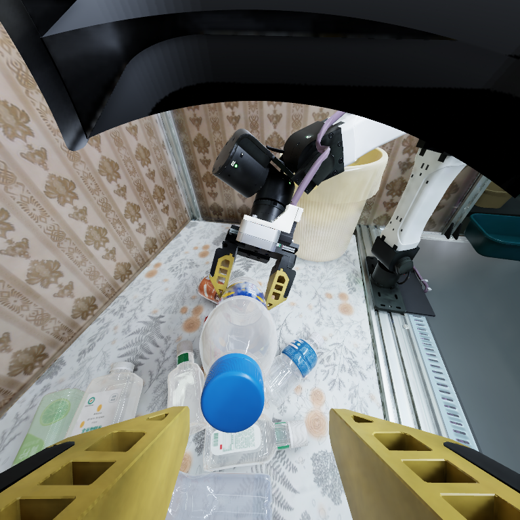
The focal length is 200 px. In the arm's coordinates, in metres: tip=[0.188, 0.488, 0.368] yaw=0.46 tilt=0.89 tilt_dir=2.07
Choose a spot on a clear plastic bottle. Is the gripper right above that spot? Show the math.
Clear plastic bottle: pixel (241, 312)
Going straight down, the gripper lands at: (272, 463)
Error right in the image ≈ -0.014 m
Error up in the image ≈ 0.063 m
Image right, in the arm's axes = (cos(yaw), sin(yaw)) = (cos(0.46), sin(0.46)) = (0.896, 0.444)
Image up, in the arm's axes = (-sin(yaw), cos(yaw)) = (-0.444, 0.896)
Move = error right · image right + error up · image up = -0.014 · (0.896, 0.444) + 0.063 · (-0.444, 0.896) = (-0.041, 0.050) m
New position = tip + move = (0.188, 0.488) + (-0.041, 0.050) = (0.147, 0.538) m
Length of the move = √((-0.041)² + 0.050²) = 0.065 m
Lined up (within 0.02 m)? 0.065 ≥ 0.02, so no
